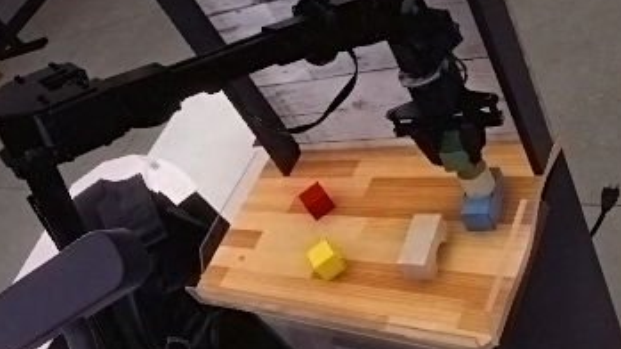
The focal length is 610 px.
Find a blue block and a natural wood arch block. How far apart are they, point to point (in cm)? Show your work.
Blue block: pixel (472, 211), depth ≈ 60.4 cm
Natural wood arch block: pixel (419, 264), depth ≈ 60.1 cm
Gap across the image ≈ 7.5 cm
Depth gap = 60.4 - 60.1 = 0.3 cm
Distance = √(gap across the image² + depth gap²) = √(7.5² + 0.3²) = 7.5 cm
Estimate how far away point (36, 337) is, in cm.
27.2
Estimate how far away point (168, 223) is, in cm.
99.4
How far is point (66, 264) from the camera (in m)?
0.263
